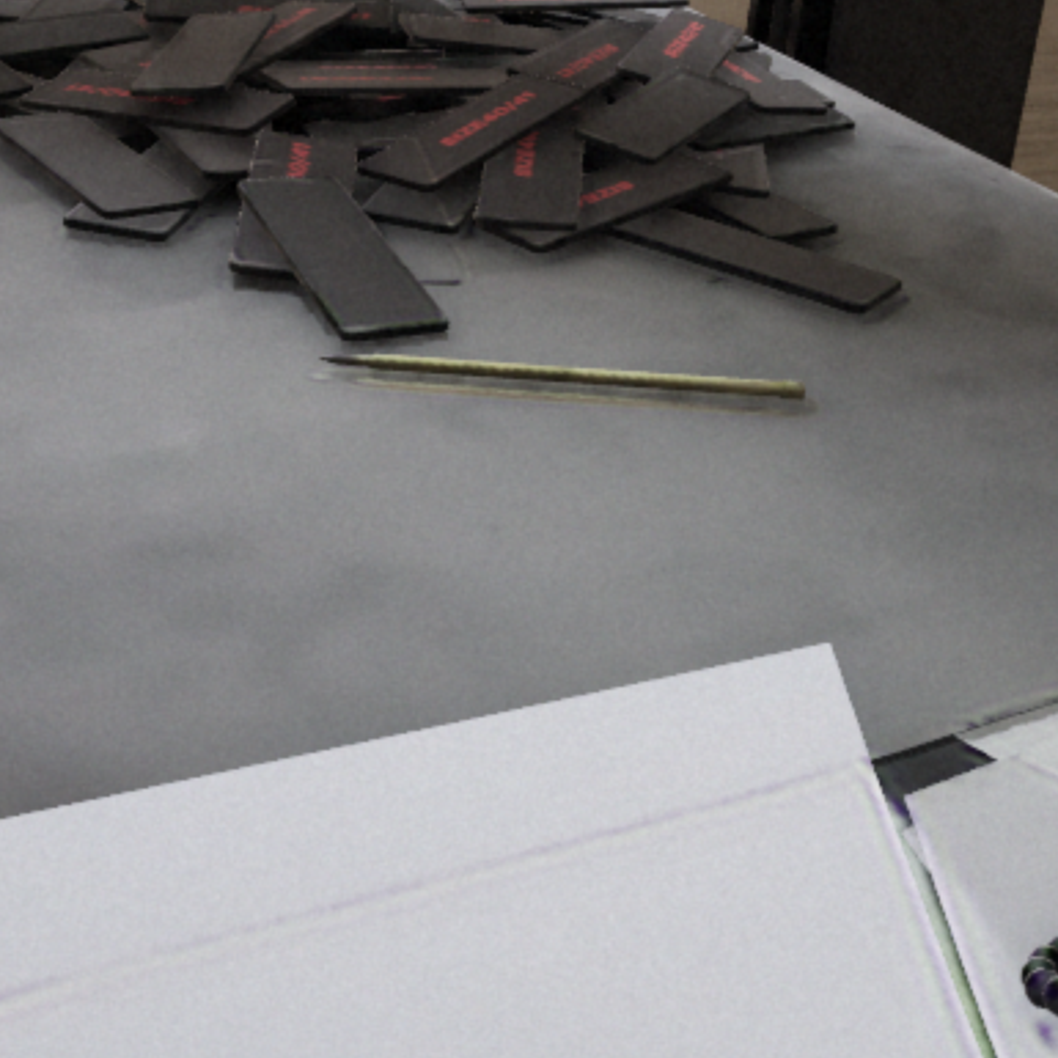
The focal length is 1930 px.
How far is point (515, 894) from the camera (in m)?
0.233
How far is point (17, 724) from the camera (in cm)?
25.4
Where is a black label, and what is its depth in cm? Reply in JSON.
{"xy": [507, 122], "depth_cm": 47.5}
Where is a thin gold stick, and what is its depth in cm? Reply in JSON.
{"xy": [702, 386], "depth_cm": 36.8}
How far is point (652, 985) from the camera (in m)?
0.221
